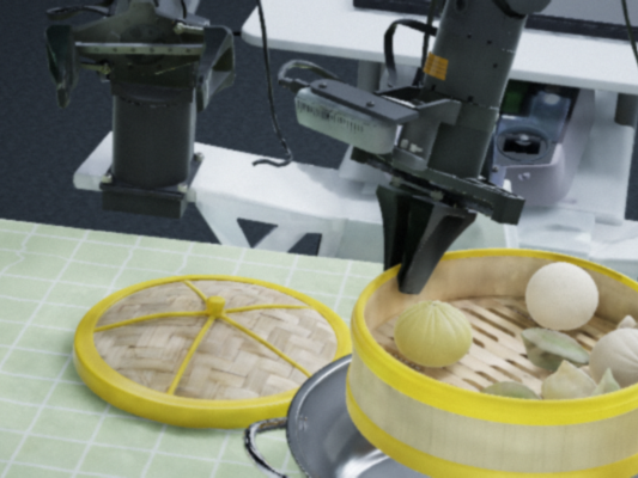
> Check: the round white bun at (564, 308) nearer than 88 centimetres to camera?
no
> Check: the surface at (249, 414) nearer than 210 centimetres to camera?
yes
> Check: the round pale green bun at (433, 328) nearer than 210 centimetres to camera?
yes
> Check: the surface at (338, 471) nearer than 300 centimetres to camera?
yes
